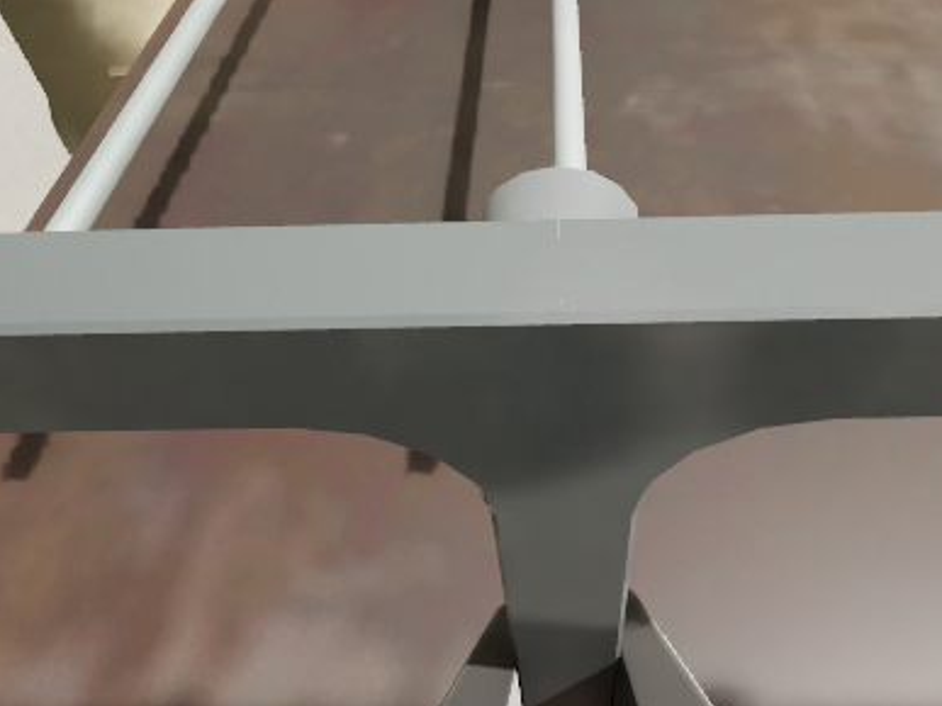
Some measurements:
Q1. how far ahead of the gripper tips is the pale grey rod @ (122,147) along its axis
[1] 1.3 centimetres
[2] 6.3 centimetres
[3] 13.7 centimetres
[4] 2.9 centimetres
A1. [3]

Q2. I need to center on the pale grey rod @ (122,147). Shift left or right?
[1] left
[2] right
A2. [1]

